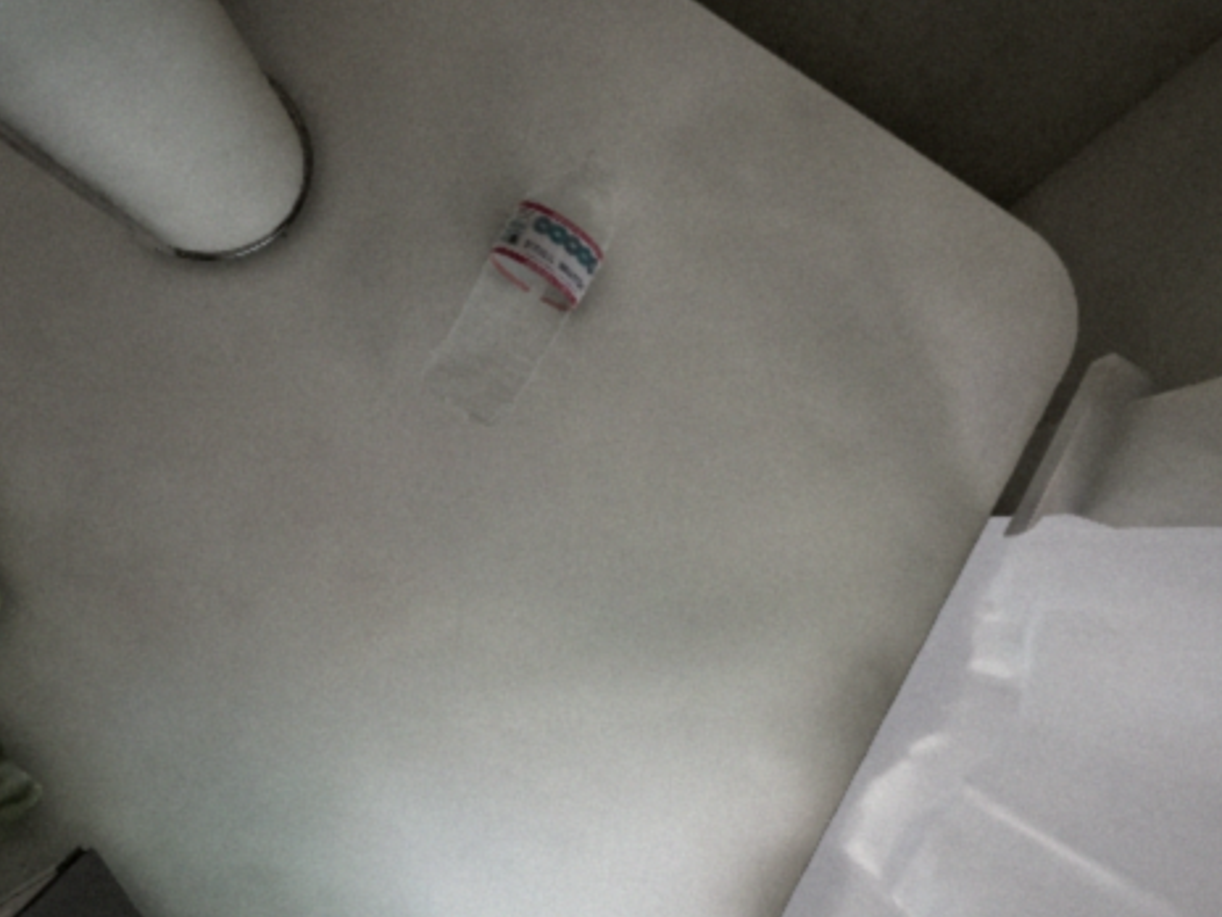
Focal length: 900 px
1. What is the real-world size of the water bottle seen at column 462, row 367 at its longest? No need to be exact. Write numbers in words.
Twenty centimetres
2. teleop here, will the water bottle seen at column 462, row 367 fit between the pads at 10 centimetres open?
Yes
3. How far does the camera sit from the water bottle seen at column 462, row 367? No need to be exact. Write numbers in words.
Fifty-seven centimetres
